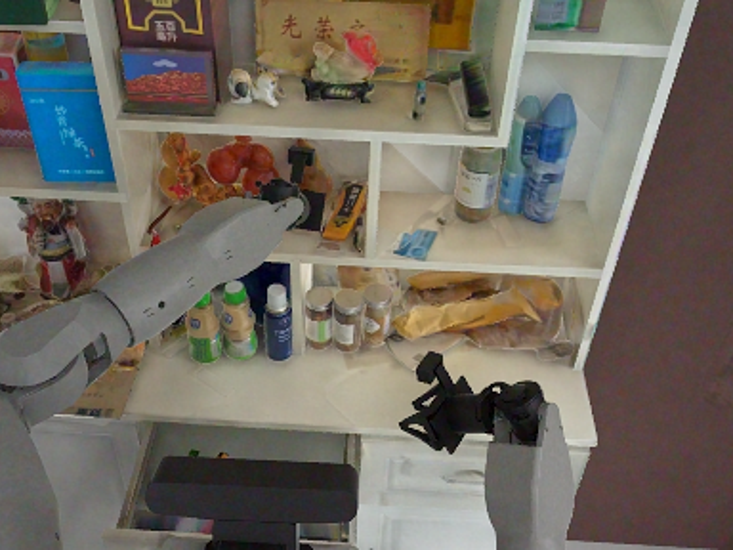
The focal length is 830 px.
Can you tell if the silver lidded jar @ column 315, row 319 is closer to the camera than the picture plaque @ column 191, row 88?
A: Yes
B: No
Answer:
B
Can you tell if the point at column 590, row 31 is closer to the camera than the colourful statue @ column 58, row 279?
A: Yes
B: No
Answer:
A
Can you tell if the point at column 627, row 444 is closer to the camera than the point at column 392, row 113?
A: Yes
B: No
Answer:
B
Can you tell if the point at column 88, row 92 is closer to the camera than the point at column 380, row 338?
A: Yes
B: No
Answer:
A
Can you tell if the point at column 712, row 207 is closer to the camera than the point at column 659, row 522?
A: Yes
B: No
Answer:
A
